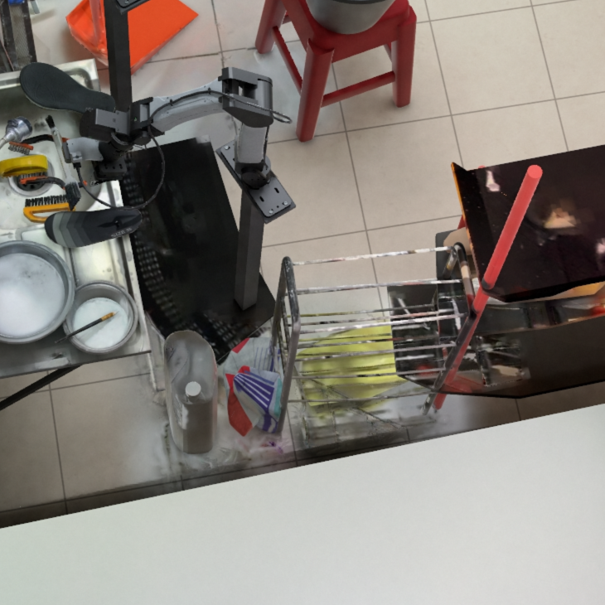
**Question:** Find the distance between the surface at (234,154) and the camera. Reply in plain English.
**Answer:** Roughly 4.22 m from the viewpoint.

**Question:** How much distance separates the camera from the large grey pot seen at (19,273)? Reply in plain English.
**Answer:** I'd estimate 4.18 m.

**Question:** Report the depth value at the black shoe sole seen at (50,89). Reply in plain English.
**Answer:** Somewhere near 4.38 m.

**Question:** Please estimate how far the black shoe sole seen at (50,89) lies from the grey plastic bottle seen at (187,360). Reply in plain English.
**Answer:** My estimate is 0.77 m.

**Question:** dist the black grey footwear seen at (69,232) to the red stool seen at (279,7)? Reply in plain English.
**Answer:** approx 1.10 m

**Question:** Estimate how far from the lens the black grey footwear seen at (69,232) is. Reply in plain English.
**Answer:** 4.27 m from the camera.

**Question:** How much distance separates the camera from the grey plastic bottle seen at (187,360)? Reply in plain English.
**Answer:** That's 4.72 m.

